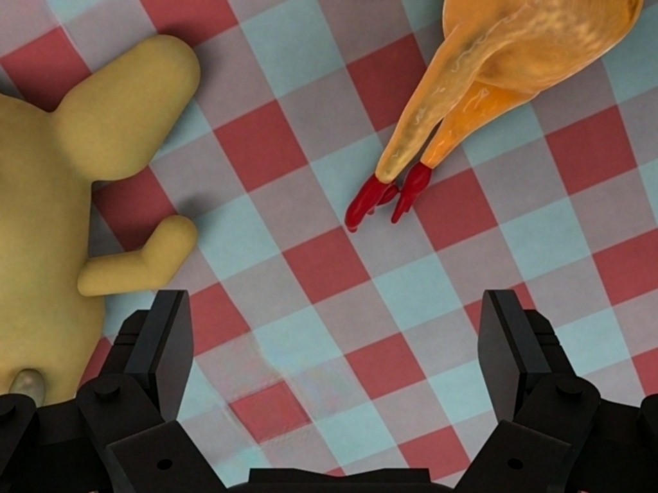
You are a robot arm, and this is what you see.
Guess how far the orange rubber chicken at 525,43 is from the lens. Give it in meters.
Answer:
0.320 metres
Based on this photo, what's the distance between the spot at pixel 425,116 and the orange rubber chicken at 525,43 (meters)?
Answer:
0.053 metres
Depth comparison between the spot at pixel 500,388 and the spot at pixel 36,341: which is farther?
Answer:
the spot at pixel 36,341
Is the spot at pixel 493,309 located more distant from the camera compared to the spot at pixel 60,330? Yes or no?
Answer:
no
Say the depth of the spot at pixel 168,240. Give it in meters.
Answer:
0.378 metres
